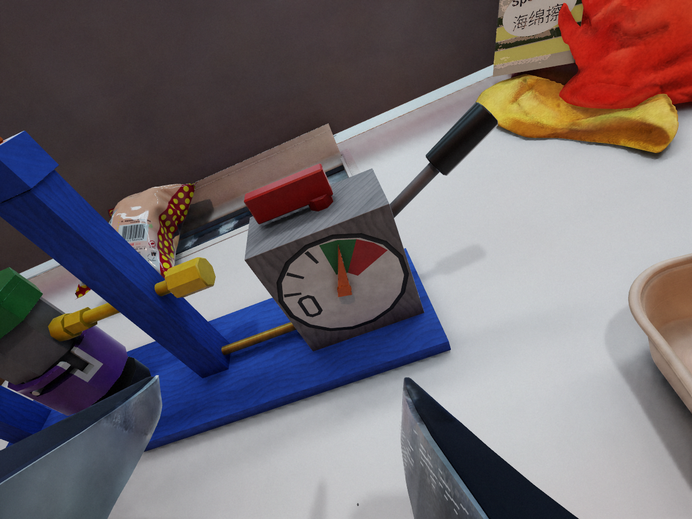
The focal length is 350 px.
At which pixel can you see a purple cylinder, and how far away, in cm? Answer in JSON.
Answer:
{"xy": [110, 359], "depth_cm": 28.8}

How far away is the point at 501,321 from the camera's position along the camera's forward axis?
262 millimetres

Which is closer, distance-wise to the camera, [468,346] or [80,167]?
[468,346]

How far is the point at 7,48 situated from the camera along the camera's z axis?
1.432 ft

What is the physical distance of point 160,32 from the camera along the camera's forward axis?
45.7 cm

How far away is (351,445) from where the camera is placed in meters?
0.23

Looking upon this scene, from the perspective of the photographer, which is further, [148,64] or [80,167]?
[80,167]

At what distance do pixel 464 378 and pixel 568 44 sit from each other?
403 mm

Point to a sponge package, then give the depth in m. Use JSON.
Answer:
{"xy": [529, 37], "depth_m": 0.428}

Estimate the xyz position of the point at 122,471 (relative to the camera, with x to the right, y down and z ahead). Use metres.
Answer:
(-0.050, 0.048, 0.078)

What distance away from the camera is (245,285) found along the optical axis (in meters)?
0.41

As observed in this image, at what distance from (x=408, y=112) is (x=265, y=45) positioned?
9.89 inches

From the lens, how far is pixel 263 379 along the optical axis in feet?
0.92

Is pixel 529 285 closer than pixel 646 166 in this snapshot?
Yes

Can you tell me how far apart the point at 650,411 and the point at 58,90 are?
70.3cm

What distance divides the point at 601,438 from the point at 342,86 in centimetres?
53.0

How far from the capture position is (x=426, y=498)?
6.6 centimetres

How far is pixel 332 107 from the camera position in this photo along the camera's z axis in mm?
558

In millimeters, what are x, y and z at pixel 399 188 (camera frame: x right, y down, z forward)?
(68, -89, 438)
